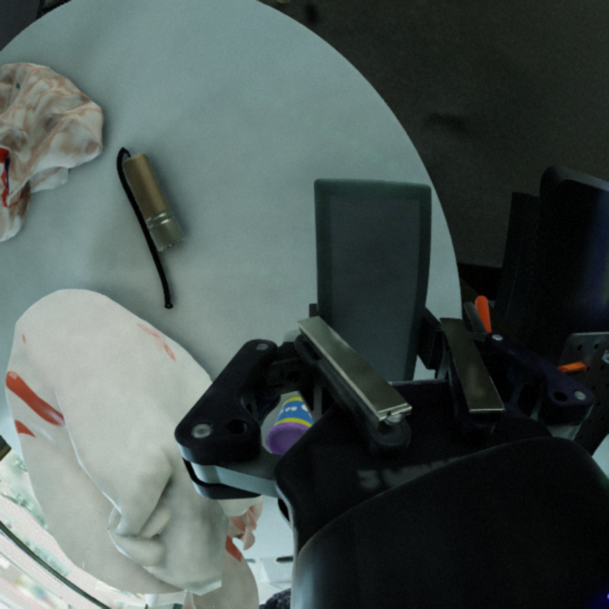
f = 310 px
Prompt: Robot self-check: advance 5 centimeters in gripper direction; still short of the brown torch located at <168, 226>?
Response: yes

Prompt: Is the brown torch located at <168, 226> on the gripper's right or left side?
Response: left

